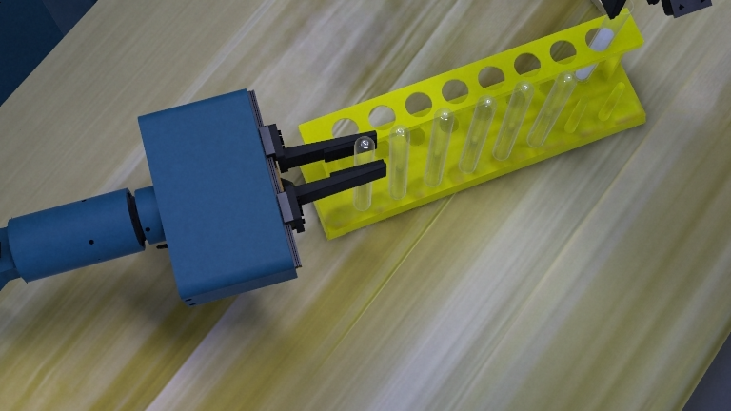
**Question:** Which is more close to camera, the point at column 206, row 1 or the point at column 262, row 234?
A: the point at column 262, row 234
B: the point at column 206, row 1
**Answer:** A

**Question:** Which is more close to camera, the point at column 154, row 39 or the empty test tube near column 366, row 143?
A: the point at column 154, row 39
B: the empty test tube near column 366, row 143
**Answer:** B

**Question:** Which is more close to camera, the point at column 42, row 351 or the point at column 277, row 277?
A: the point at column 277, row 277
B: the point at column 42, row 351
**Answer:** A

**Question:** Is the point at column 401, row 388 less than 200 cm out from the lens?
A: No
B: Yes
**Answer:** B

